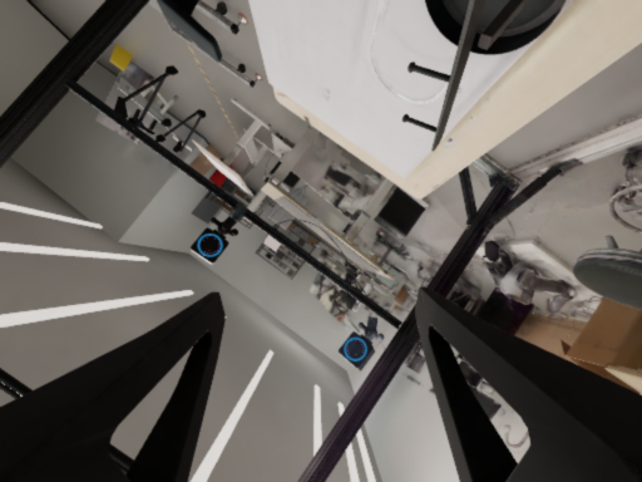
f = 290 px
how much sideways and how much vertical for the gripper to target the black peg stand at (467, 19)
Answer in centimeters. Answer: right by 9.4, up by 10.6
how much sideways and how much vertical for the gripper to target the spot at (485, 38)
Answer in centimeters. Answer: right by 11.8, up by 9.8
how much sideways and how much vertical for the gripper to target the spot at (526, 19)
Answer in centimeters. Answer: right by 23.9, up by 12.7
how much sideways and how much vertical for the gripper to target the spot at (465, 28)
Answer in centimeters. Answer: right by 9.5, up by 10.2
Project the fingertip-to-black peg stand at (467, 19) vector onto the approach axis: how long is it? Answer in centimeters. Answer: 14.1
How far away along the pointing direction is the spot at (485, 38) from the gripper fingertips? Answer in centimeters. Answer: 16.0
